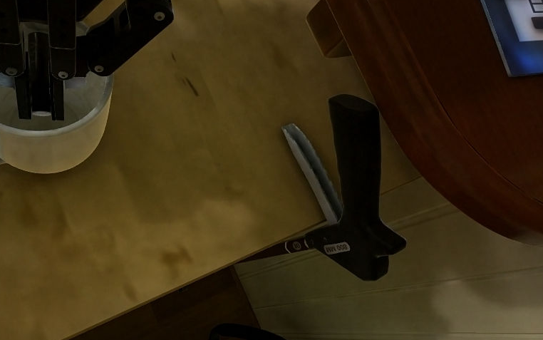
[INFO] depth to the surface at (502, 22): 34.6 centimeters.
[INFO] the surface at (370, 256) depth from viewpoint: 38.3 centimeters.
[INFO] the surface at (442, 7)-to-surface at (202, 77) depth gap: 9.9 centimeters.
